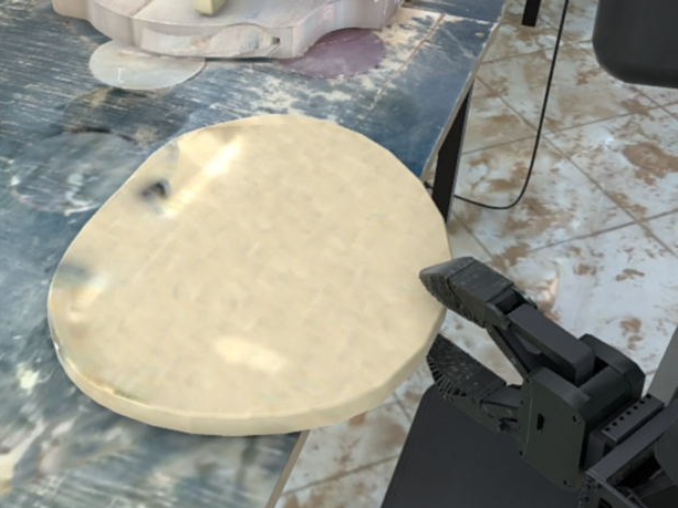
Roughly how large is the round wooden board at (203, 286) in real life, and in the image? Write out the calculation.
True span ~ 30.7 cm
Endpoints: (47, 316), (448, 241)
Span in the image = sqrt((448 - 47)**2 + (316 - 241)**2) = 408 px
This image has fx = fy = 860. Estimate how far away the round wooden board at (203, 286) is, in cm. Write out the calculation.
Depth = focal length * true span / span in the image = 860 * 30.7 / 408 = 64.7 cm
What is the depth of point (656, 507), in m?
1.023
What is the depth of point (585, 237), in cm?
229.9
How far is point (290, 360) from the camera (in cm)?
57.6
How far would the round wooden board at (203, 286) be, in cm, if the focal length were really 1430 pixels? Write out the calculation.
Depth = focal length * true span / span in the image = 1430 * 30.7 / 408 = 107.6 cm
